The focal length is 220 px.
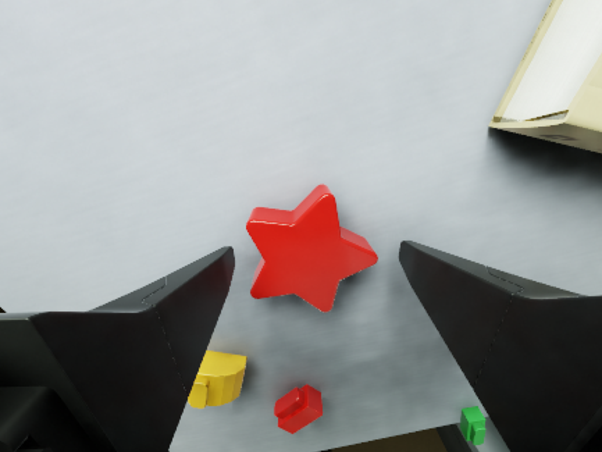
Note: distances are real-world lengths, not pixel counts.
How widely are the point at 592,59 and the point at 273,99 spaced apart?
0.104 m

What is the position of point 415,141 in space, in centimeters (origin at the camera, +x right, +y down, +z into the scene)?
(5.1, -3.8, 9.9)

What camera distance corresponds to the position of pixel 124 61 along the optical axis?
0.085m

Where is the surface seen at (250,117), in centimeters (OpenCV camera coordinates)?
(-2.2, -4.7, 9.4)

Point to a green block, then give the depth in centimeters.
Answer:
(477, 436), 17.0 centimeters

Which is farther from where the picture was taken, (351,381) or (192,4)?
(351,381)

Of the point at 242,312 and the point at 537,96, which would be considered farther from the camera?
the point at 242,312

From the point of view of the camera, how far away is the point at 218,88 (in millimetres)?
89

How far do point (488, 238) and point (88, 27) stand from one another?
20.2 centimetres

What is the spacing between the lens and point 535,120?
80 millimetres

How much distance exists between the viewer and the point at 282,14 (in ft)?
0.265

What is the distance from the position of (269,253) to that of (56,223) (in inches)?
4.44

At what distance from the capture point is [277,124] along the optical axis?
0.095 meters

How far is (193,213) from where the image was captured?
0.362 feet

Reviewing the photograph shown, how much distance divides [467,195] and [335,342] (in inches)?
4.64

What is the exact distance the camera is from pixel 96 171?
101 millimetres

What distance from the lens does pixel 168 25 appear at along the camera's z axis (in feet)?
0.267

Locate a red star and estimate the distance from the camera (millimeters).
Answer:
(310,263), 101 millimeters

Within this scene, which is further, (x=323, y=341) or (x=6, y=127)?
(x=323, y=341)
